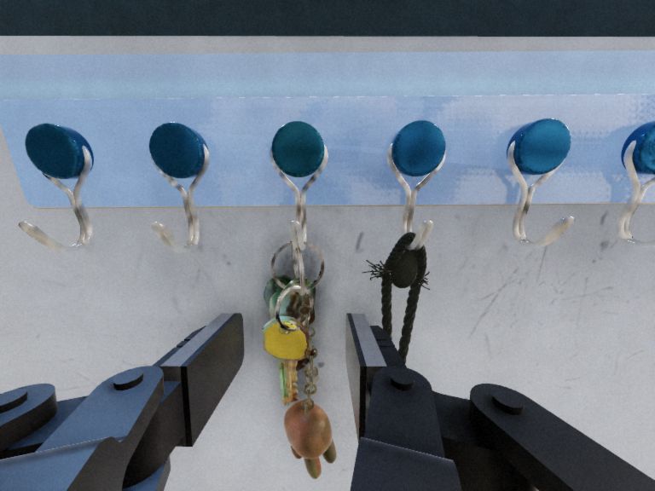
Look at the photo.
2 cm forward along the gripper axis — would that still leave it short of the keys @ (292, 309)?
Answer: No
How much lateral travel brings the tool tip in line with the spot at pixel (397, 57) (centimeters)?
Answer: My estimate is 3.8 cm right.
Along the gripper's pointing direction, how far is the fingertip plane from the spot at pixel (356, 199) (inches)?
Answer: Close to 0.5 in.
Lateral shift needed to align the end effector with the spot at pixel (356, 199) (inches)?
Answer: Just about 1.0 in right.
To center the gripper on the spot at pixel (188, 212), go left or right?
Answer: Left, that's it.
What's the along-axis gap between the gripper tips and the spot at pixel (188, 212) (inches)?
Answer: Looks like 0.3 in.
